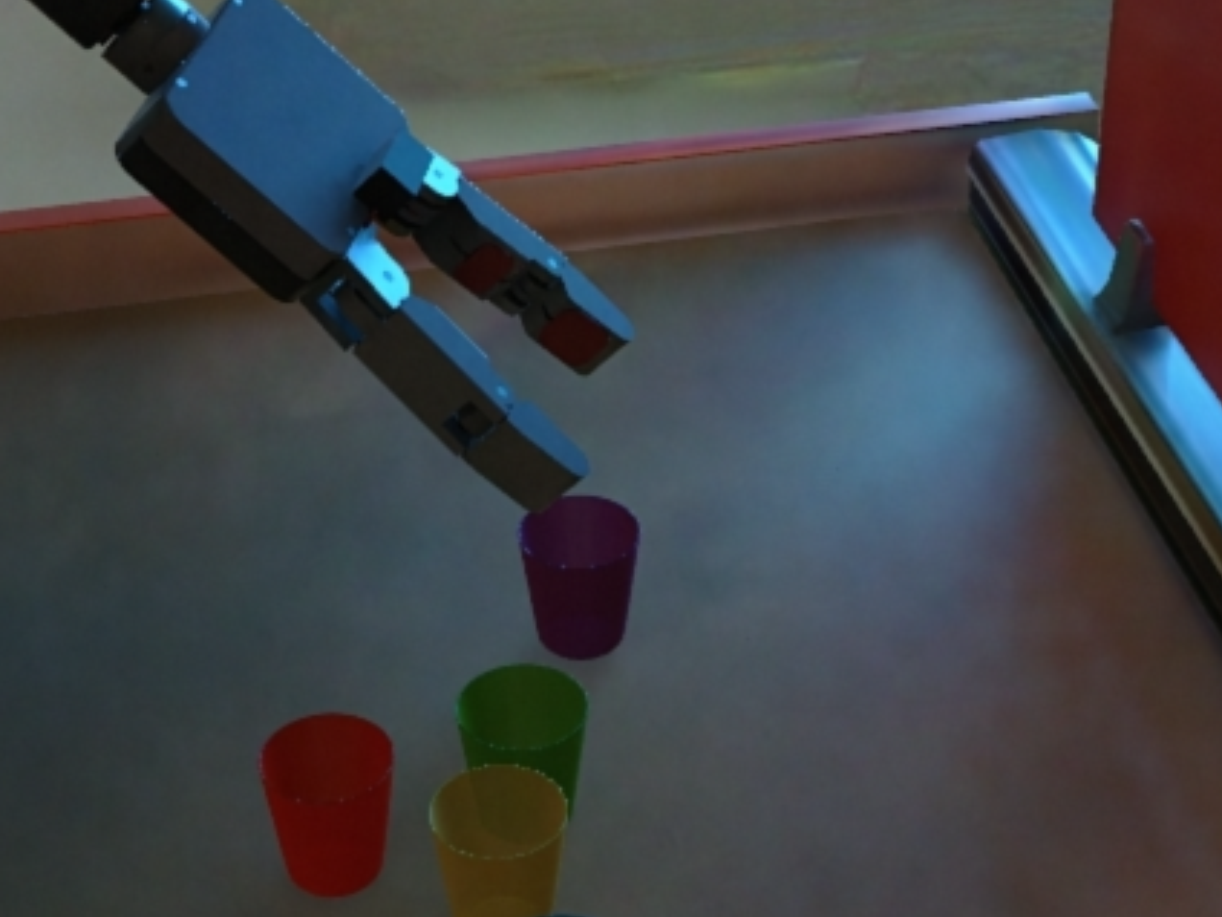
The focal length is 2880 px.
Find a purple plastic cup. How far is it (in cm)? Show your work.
Location: (574, 566)
Edges: (579, 496), (579, 659)
Apparent size = 659 − 496 = 163 px
Real size ≈ 10.4 cm
Distance = focal length × real size ÷ apparent size = 2880 × 10.4 ÷ 163 = 183.8 cm
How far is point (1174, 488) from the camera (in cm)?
193.7
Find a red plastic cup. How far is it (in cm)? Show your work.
Location: (315, 771)
Edges: (327, 712), (327, 896)
Apparent size = 896 − 712 = 184 px
Real size ≈ 10.4 cm
Distance = focal length × real size ÷ apparent size = 2880 × 10.4 ÷ 184 = 162.8 cm
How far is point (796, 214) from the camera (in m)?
2.32
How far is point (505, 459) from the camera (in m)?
1.37
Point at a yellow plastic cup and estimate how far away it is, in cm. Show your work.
Location: (511, 840)
Edges: (440, 869), (564, 838)
Apparent size = √((564 − 440)² + (869 − 838)²) = 128 px
Real size ≈ 7.2 cm
Distance = focal length × real size ÷ apparent size = 2880 × 7.2 ÷ 128 = 162.0 cm
